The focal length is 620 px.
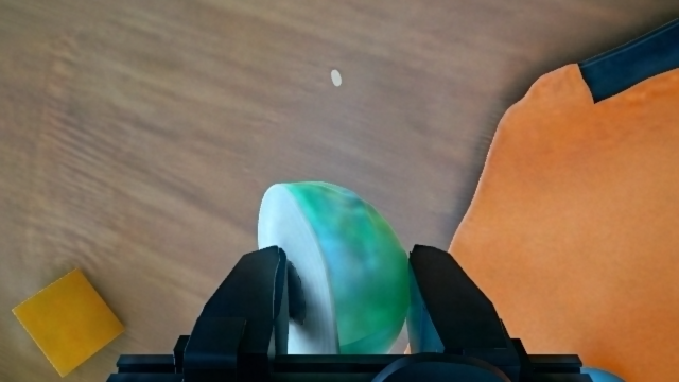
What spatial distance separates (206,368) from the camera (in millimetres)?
119

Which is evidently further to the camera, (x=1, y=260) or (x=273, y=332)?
(x=1, y=260)

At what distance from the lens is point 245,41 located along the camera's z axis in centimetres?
21.8

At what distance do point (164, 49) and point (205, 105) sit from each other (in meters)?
0.026

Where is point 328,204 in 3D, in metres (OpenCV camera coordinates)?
(-0.003, 0.003, 0.151)

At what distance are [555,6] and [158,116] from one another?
5.93 inches

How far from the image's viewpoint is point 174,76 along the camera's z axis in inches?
9.22

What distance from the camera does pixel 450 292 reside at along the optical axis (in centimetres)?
14.1

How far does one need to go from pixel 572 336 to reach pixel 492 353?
99 mm

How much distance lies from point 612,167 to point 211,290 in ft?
0.541

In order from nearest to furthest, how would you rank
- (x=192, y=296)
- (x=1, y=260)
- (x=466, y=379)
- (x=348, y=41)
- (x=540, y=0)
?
(x=466, y=379)
(x=540, y=0)
(x=348, y=41)
(x=192, y=296)
(x=1, y=260)

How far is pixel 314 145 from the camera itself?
22.1 cm

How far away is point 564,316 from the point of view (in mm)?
204

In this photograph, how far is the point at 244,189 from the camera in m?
0.239

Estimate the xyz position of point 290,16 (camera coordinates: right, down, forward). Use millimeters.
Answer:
(-17, -59, 208)

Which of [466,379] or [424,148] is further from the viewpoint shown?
[424,148]

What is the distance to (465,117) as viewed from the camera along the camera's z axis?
19.7cm

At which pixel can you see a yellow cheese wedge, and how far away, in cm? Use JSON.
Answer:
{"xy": [63, 331], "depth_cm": 27.4}
